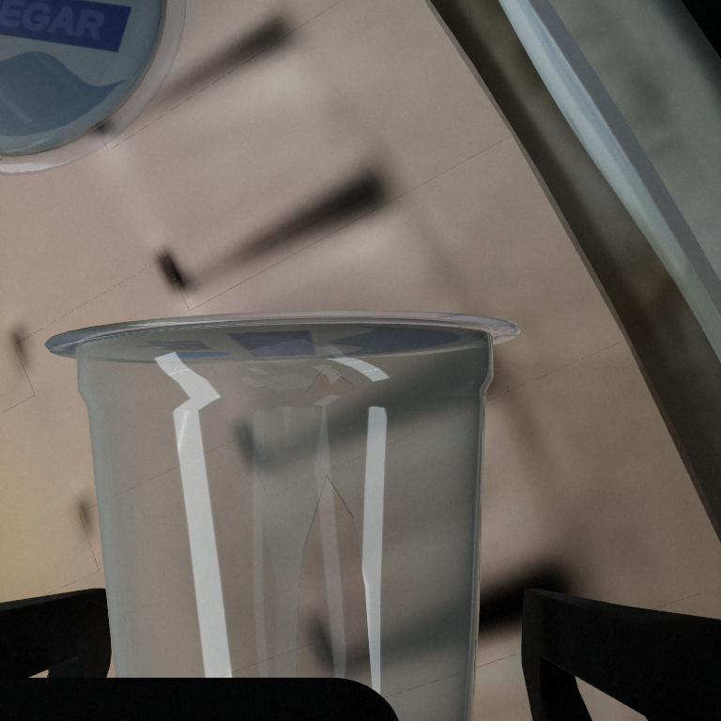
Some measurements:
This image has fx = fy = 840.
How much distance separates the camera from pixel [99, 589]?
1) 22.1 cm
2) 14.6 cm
2) 14.6 cm
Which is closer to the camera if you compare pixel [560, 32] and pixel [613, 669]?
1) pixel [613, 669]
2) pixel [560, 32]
1) pixel [613, 669]
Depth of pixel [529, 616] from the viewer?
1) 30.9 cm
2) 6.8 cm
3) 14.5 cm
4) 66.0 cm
3) 14.5 cm
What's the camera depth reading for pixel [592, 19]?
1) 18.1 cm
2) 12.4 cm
2) 12.4 cm
